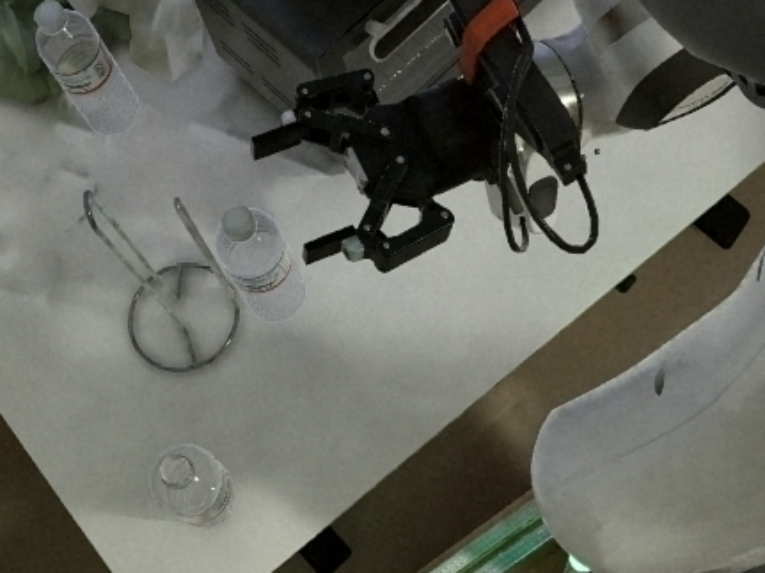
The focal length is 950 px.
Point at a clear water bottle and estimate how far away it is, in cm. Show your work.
Pixel: (107, 109)
Opposite edges: (64, 91), (113, 58)
Span in pixels = √((113 − 64)² + (91 − 58)²) = 59 px
Actual span ≈ 6.3 cm
Distance = focal length × actual span ÷ span in pixels = 950 × 6.3 ÷ 59 = 101.4 cm
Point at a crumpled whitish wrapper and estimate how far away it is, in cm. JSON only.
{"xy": [167, 38], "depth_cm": 110.8}
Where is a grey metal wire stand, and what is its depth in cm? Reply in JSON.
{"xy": [222, 279], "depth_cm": 94.1}
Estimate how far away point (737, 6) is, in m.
0.240
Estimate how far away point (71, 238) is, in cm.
108.4
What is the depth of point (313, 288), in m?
1.006
